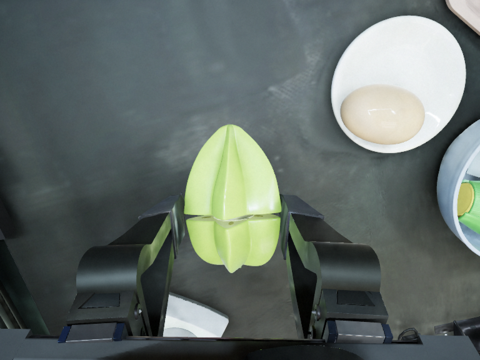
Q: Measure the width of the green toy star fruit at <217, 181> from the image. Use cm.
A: 5.0 cm
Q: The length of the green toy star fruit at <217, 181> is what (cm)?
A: 7.1 cm
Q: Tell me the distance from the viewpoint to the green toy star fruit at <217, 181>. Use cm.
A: 18.2 cm
